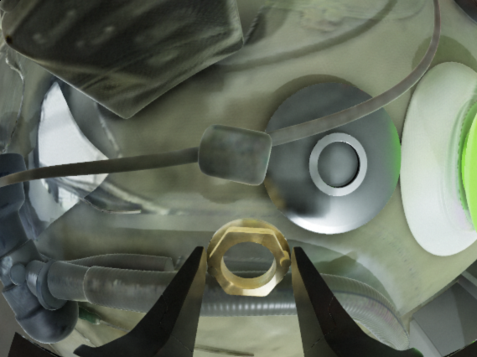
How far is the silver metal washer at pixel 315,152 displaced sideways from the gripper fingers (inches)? Around 2 inches to the right.
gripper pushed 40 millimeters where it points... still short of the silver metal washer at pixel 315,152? Yes.
